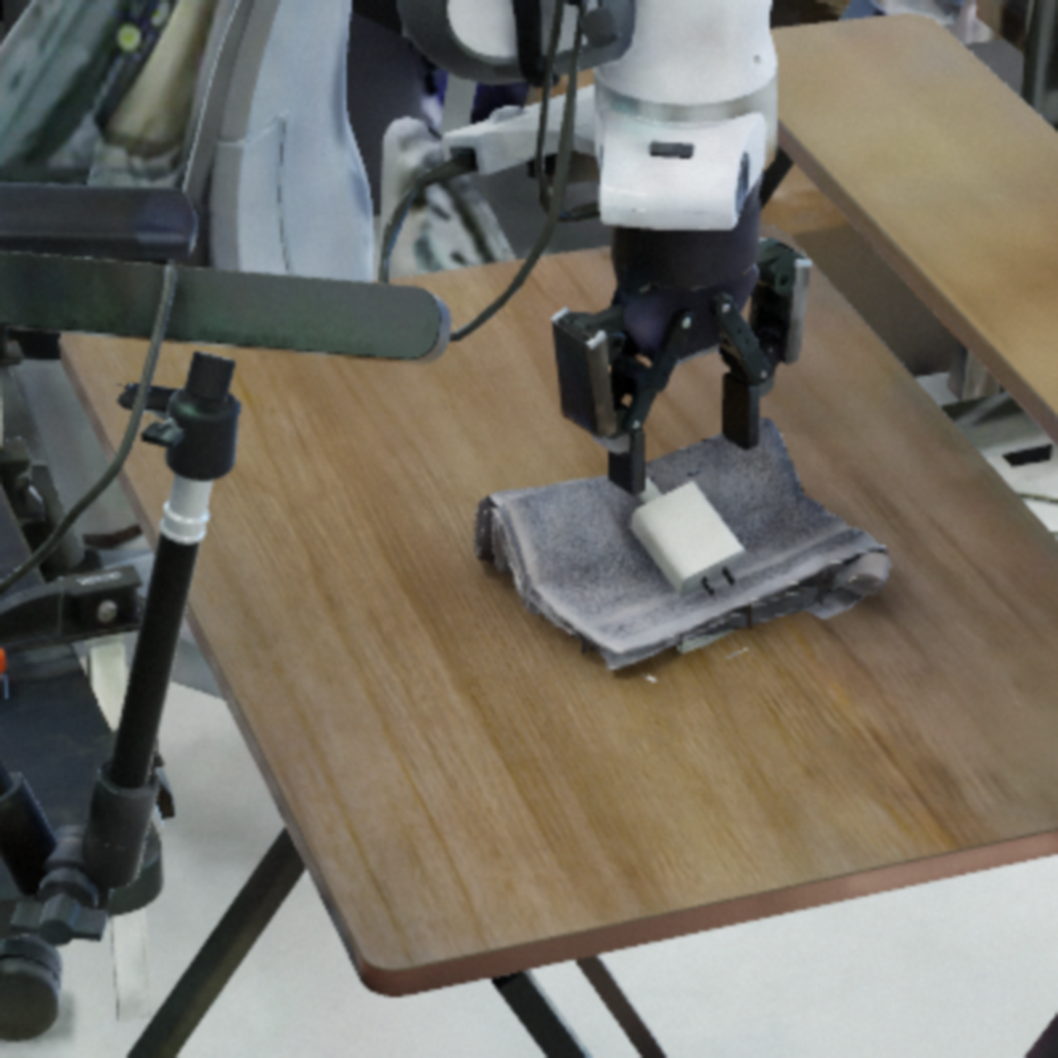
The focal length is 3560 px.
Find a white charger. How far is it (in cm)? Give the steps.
Position in the image: (689, 532)
Edges: (653, 559), (716, 511)
Apparent size = √((716 − 653)² + (559 − 511)²) = 79 px
Actual size ≈ 4.0 cm
Distance = focal length × actual size / apparent size = 3560 × 4.0 / 79 = 180.3 cm
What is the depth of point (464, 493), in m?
1.912
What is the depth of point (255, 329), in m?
1.288
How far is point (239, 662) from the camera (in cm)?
176.7
